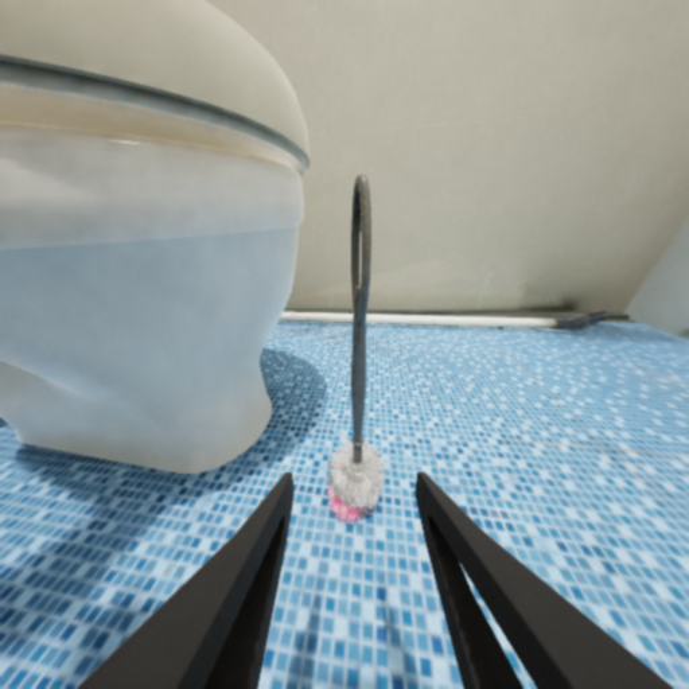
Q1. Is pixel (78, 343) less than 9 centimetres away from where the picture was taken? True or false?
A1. false

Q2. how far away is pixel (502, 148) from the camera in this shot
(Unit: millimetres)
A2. 636 millimetres.

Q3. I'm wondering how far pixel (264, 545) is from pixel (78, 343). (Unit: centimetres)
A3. Best guess: 22.3 centimetres.

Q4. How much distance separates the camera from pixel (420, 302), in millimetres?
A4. Somewhere near 897 millimetres.

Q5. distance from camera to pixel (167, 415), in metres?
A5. I'd say 0.265 metres.

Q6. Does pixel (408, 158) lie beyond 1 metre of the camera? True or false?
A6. false

